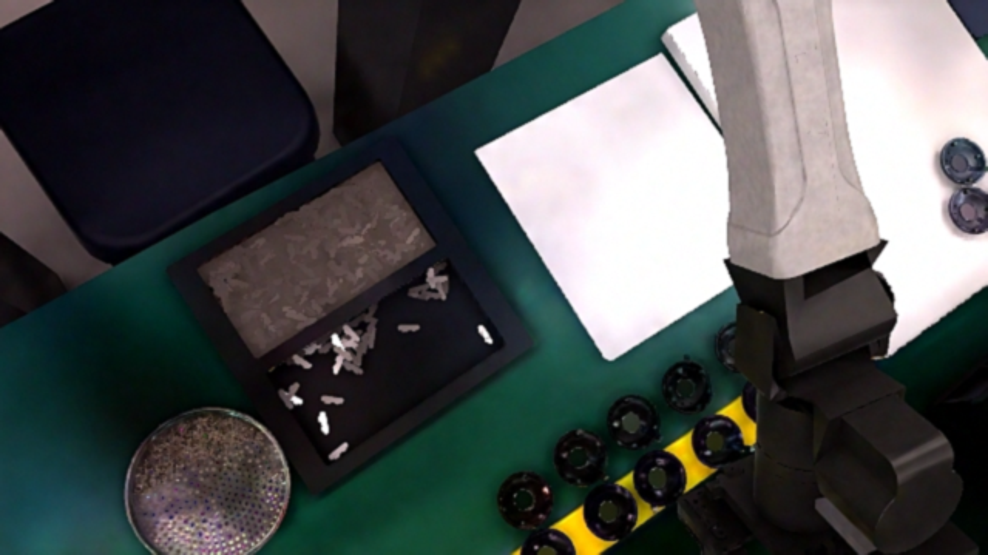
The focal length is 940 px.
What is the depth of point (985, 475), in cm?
77.7
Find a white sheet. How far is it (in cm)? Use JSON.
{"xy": [646, 245], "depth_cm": 77.6}
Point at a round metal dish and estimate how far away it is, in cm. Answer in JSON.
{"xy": [213, 489], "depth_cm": 67.5}
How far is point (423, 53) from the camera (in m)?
0.982
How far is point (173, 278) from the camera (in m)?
0.692
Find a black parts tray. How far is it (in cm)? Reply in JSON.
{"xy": [446, 341], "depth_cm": 72.8}
